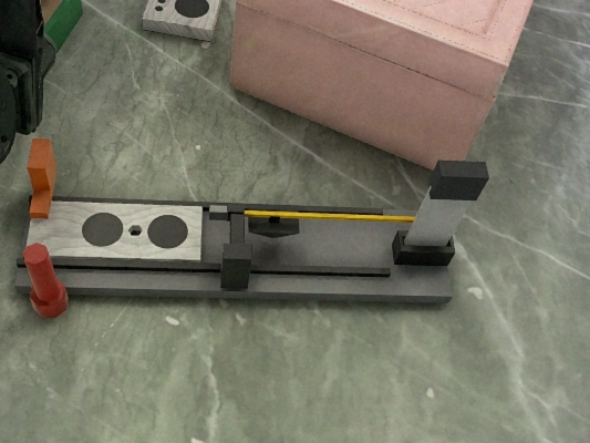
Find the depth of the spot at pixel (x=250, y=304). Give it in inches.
about 17.2 in
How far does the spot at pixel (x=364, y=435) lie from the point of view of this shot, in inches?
about 15.9 in
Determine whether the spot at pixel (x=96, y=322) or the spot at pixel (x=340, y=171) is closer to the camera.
the spot at pixel (x=96, y=322)
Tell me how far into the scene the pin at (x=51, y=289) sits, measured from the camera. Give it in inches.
about 15.6 in
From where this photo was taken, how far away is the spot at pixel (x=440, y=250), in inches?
about 17.5 in
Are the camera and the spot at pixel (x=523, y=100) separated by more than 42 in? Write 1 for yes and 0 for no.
0
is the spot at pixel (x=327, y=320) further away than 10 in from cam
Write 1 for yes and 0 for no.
1
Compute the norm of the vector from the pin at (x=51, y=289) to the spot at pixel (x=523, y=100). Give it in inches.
about 14.5 in
